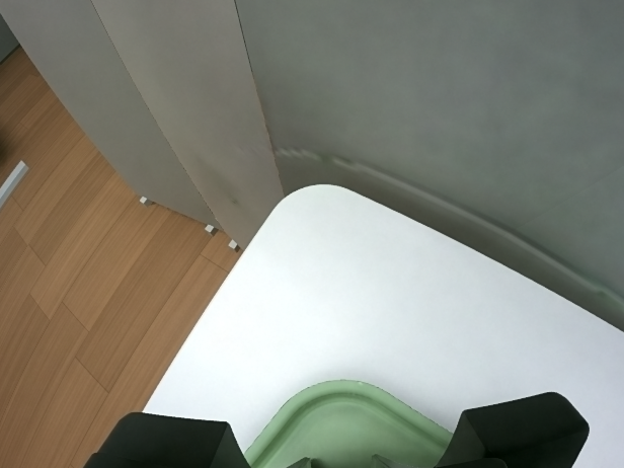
Q: Estimate the depth separation of the surface at 90,162 relative to the surface at 454,59. (Unit: inches) Tell me briefly.
A: About 44.5in further away.
Q: Of the surface at 564,242 and the surface at 18,466, which is a longer way from the camera? Answer in a sentence.
A: It's the surface at 18,466.
Q: What's farther from the viewpoint: the surface at 520,182 or the surface at 288,216? Tell me briefly.
A: The surface at 288,216, I'd say.
Q: how far is it the surface at 90,162 to the surface at 454,59
(Unit: inches) Tell me briefly.
A: ~60.4in
Q: How distant is the surface at 288,216 from the surface at 564,242? (Unit: inches) Tell me briefly.
A: Somewhere around 6.6in.
